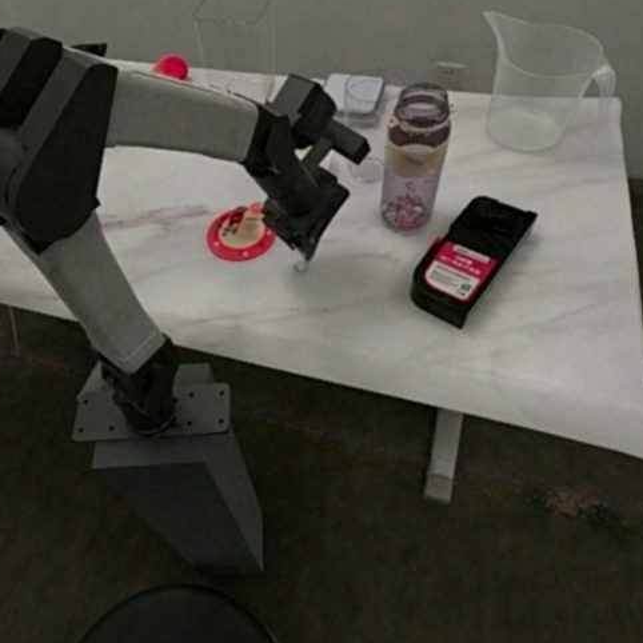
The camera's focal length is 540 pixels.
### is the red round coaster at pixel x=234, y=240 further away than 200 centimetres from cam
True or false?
False.

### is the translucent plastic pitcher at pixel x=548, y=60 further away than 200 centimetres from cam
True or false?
False.

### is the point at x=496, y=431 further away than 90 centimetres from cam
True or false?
True.

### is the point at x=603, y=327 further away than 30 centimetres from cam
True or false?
True.

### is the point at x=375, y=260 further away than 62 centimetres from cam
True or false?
True.

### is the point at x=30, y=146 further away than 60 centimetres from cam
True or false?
False.

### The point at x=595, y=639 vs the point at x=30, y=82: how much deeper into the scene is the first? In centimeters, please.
~78.5 centimetres.

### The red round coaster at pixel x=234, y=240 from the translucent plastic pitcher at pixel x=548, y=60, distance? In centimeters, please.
~61.1 centimetres.

